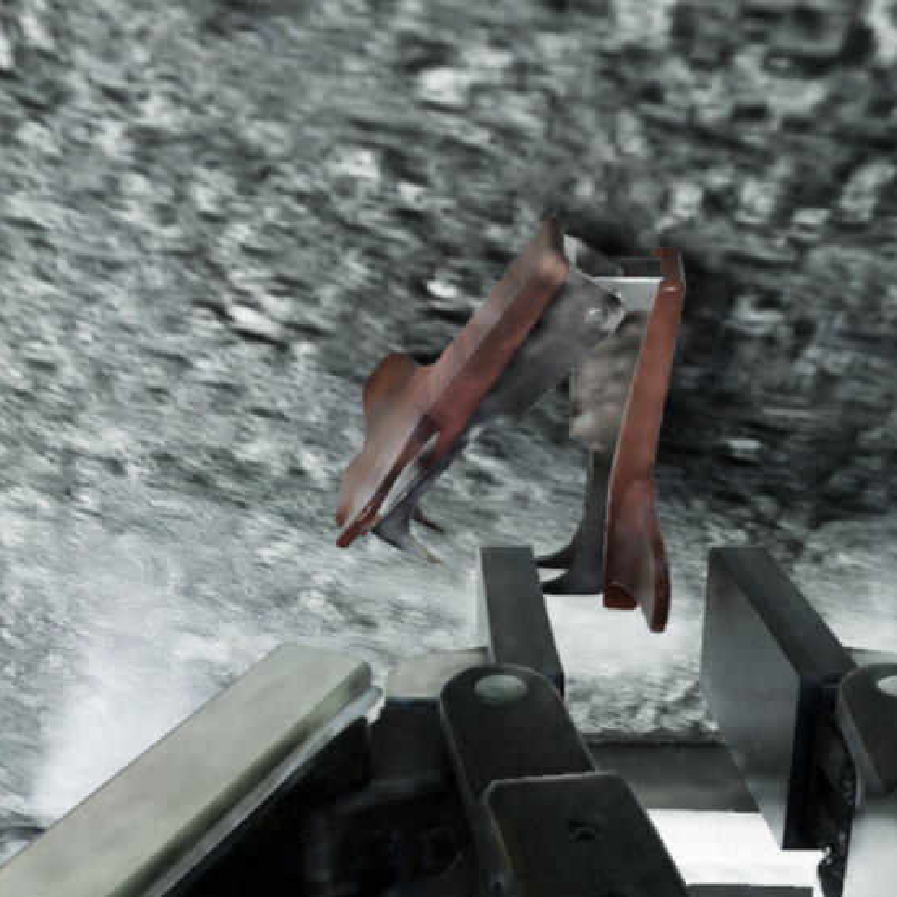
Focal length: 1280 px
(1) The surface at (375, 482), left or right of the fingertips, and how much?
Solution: Left by 3.2 centimeters.
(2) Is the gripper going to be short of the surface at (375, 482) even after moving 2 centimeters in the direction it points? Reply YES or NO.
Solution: NO.
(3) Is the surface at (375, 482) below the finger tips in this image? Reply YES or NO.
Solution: NO.
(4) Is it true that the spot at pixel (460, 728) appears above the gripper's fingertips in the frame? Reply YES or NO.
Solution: NO.
